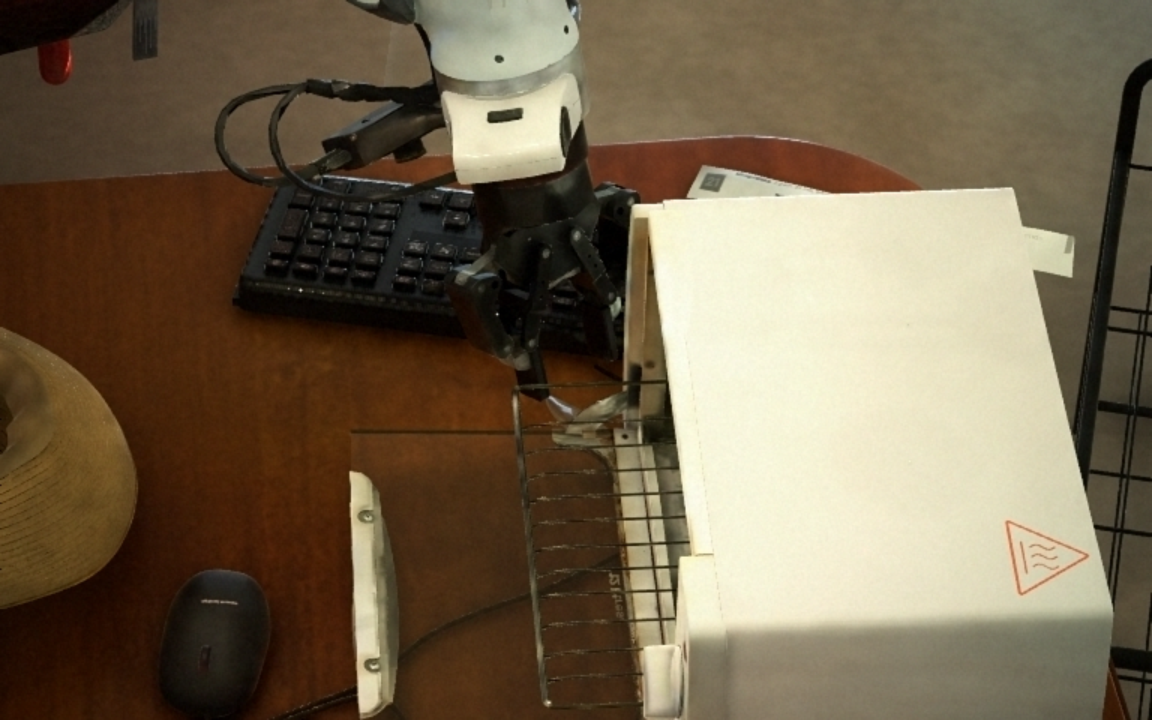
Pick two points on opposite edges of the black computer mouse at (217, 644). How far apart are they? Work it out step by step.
Real span ≈ 6.0 cm
Opposite edges: (163, 631), (265, 656)
Apparent span = sqrt((265 - 163)^2 + (656 - 631)^2) = 105 px
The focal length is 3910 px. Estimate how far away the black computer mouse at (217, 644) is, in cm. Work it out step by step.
Distance from the camera = focal length * real span / apparent span = 3910 * 6.0 / 105 = 223.4 cm
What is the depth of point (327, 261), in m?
2.509
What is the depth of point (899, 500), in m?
2.104
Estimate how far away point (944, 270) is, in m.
2.241
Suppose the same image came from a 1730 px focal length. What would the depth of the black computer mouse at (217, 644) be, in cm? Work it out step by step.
Distance from the camera = focal length * real span / apparent span = 1730 * 6.0 / 105 = 98.9 cm
